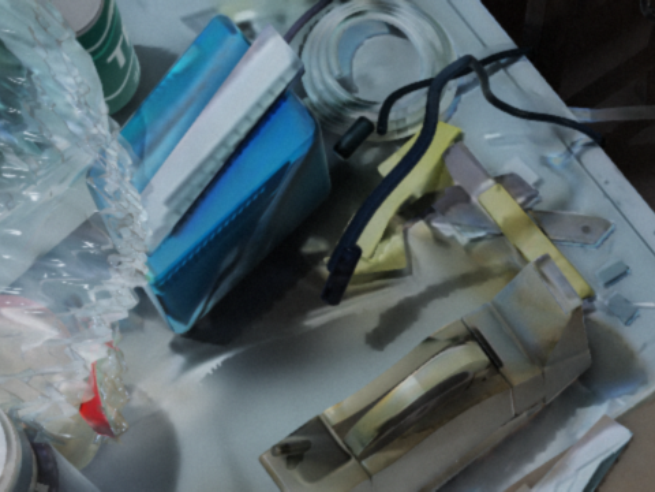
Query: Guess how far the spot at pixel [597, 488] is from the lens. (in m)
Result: about 0.928 m
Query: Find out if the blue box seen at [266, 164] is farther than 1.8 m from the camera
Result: no
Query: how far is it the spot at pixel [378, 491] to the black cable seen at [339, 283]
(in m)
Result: about 0.124 m
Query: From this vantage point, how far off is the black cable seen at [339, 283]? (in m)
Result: about 0.908 m
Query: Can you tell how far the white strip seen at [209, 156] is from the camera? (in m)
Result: about 0.915 m
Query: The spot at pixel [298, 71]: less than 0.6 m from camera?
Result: no
